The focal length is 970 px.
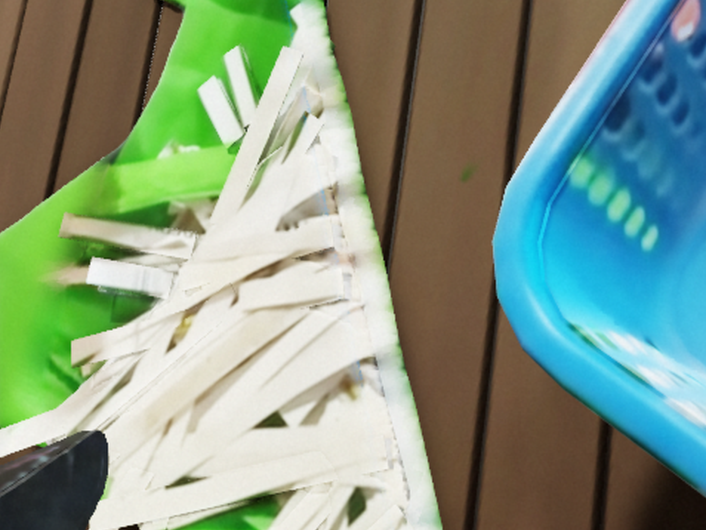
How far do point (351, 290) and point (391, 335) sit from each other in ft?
0.091

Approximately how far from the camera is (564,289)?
30.7 centimetres

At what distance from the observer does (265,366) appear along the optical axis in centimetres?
44.8

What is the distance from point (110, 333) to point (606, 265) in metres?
0.268

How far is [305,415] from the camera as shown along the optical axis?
43.6 centimetres

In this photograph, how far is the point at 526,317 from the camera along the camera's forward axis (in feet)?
0.952

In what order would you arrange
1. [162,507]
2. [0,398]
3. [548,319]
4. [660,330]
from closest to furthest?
[548,319] → [660,330] → [162,507] → [0,398]

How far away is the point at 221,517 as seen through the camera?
1.543 ft

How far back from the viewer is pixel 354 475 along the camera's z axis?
423 mm

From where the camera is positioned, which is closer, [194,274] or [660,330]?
[660,330]

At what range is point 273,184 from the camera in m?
0.474

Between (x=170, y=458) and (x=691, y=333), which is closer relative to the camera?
(x=691, y=333)

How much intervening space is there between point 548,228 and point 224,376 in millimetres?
206

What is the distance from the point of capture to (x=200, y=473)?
18.39 inches

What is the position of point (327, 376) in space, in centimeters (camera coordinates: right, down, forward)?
(-1.0, 4.9, 43.7)

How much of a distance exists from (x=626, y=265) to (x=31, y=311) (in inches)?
14.11

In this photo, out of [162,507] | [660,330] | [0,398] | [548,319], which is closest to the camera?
[548,319]

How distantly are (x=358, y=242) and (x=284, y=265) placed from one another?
0.040 meters

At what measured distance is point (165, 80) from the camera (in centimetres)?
56.7

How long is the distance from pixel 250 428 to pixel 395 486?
0.238 feet

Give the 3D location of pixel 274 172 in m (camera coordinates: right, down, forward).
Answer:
(-0.037, -0.045, 0.479)

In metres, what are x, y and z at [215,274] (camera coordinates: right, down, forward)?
(-0.065, 0.004, 0.479)
